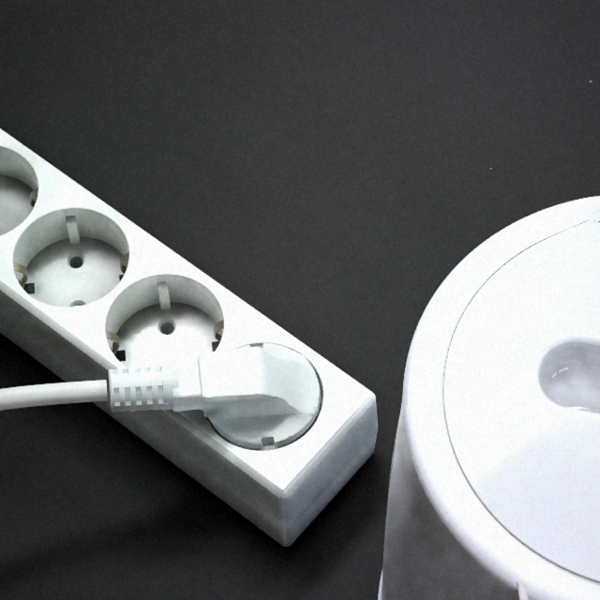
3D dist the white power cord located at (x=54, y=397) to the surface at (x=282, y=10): 22 cm.
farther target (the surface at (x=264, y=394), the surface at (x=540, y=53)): The surface at (x=540, y=53).
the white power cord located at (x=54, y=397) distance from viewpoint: 64 cm.
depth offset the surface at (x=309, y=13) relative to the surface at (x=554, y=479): 30 cm.
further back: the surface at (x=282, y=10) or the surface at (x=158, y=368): The surface at (x=282, y=10).
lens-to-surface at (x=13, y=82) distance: 78 cm.
